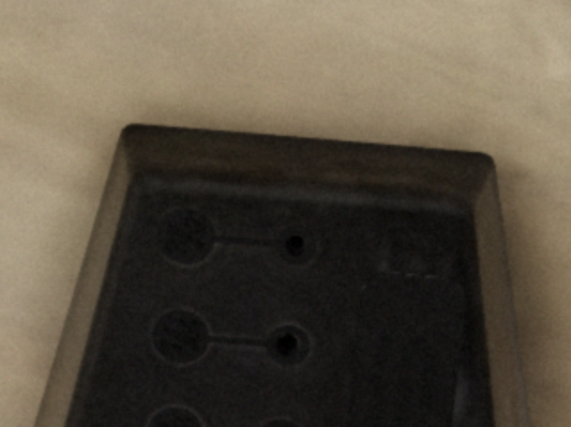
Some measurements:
I need to know: is the point at (206, 104) over 8 centimetres from the camera?
yep
I need to know: is the point at (29, 159) over 30 centimetres from the camera?
nope
I need to know: is the point at (81, 390) over 13 centimetres from the camera?
yep
I need to know: is the point at (428, 195) over 40 centimetres from the camera?
nope
I need to know: is the point at (405, 352) over 9 centimetres from the camera?
yep
I need to know: is the point at (101, 381) over 30 centimetres from the camera?
nope
Distance of the point at (77, 183) from the lens (cm)? Round it. Answer in a sentence.
That's 22 centimetres.
Length of the straight line joining the point at (405, 352) and the point at (206, 104) (cm)? Round it. Tell me briefly.
5 centimetres or so.
